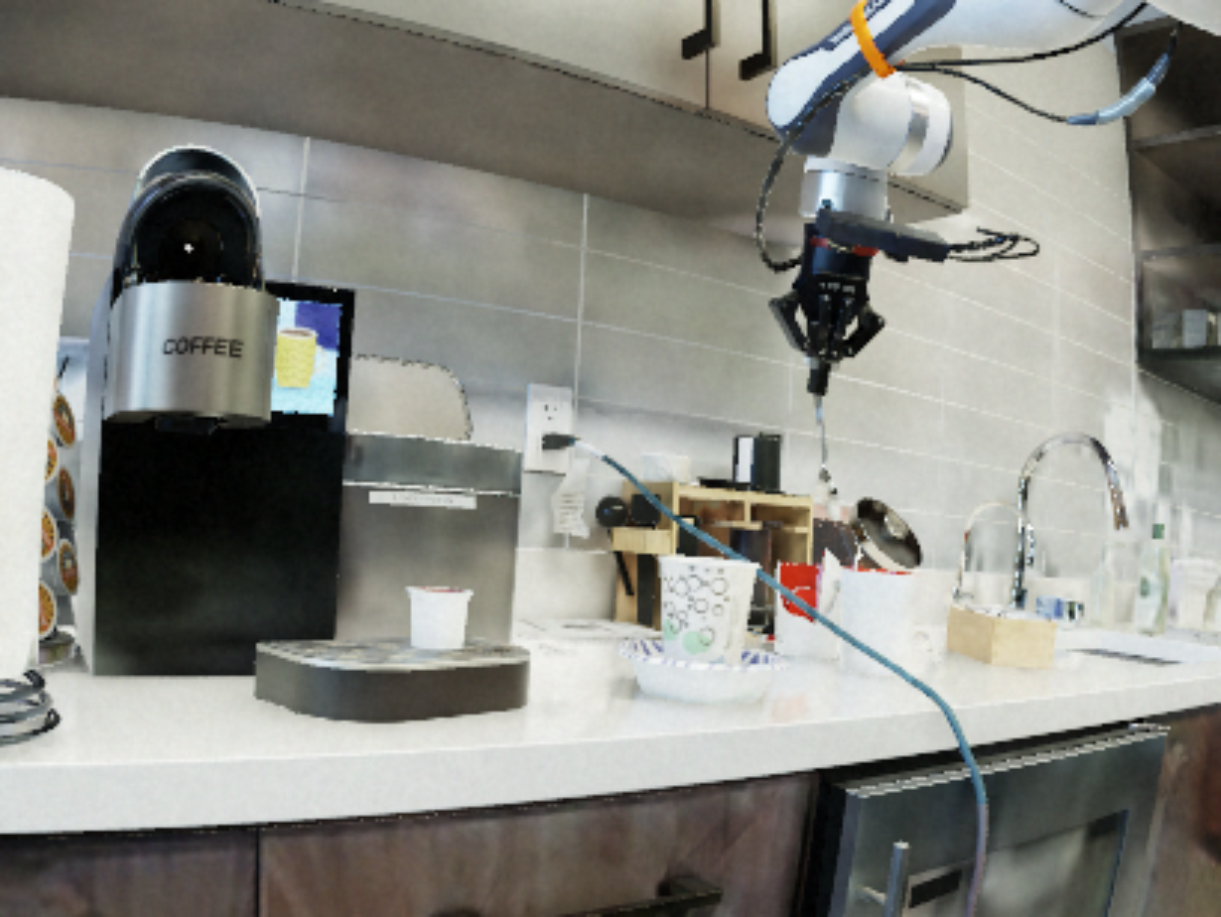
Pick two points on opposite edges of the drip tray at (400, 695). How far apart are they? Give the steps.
Real size ~ 20.2 cm
Opposite edges: (256, 684), (529, 696)
Apparent size = sqrt((529 - 256)**2 + (696 - 684)**2) = 273 px
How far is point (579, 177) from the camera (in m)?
1.258
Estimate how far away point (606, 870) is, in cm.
70.1
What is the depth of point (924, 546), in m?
1.714
